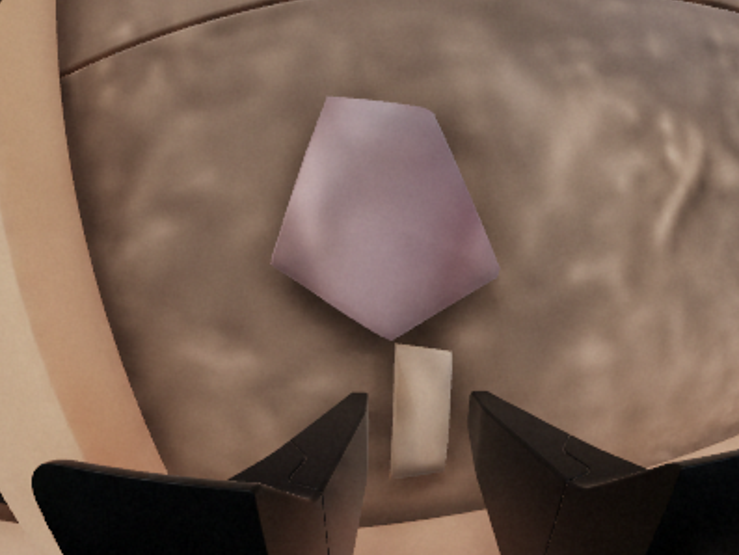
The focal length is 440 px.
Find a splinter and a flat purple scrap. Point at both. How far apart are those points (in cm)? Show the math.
Splinter: at (421, 393), depth ~ 10.3 cm
Flat purple scrap: at (354, 244), depth ~ 9.0 cm
Gap across the image ~ 3.6 cm
Depth gap = 10.3 - 9.0 = 1.3 cm
Straight-line distance = sqrt(gap across the image**2 + depth gap**2) = sqrt(3.6**2 + 1.3**2) = 3.8 cm
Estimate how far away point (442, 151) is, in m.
0.09
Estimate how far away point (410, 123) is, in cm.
8.5
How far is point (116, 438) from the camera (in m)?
0.10
